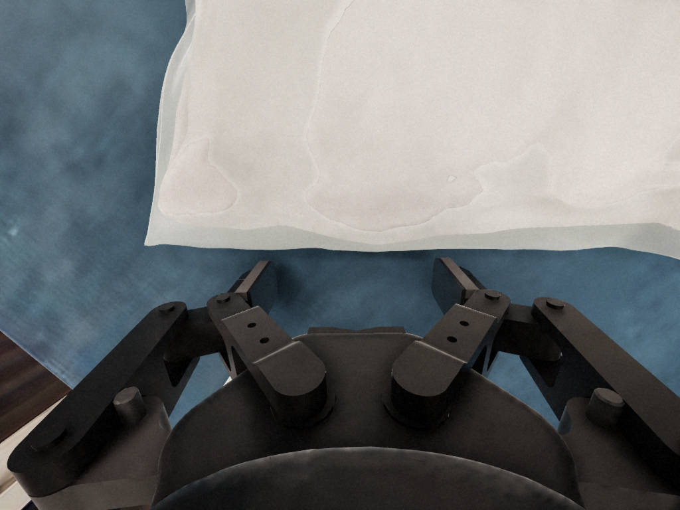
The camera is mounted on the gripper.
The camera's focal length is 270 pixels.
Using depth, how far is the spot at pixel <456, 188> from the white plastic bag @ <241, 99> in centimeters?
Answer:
8.6 centimetres
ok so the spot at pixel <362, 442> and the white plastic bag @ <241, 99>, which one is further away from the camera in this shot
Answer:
The white plastic bag @ <241, 99>
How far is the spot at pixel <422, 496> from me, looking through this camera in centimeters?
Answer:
2.3 centimetres
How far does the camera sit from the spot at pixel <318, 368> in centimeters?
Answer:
6.0 centimetres
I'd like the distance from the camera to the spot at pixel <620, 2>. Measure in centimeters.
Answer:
9.1 centimetres
